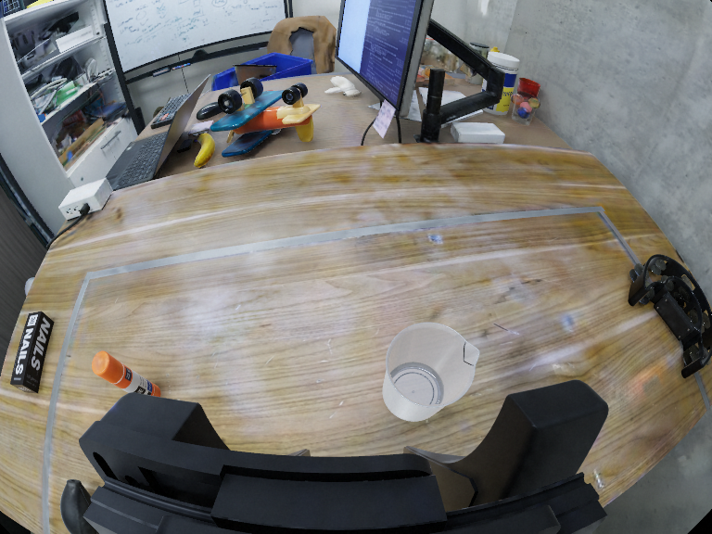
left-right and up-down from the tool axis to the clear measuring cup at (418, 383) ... 7.2 centimetres to the right, then 7.5 centimetres down
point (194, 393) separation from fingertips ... 25.9 centimetres
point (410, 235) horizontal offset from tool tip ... 8.9 centimetres to the right
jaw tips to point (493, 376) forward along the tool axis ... 16.3 centimetres
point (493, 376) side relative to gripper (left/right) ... Right
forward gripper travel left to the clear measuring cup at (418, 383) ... 16.2 centimetres
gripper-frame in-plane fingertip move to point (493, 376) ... 16.4 centimetres to the right, then 7.7 centimetres down
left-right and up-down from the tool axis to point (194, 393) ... 18.8 centimetres to the left, then 9.3 centimetres down
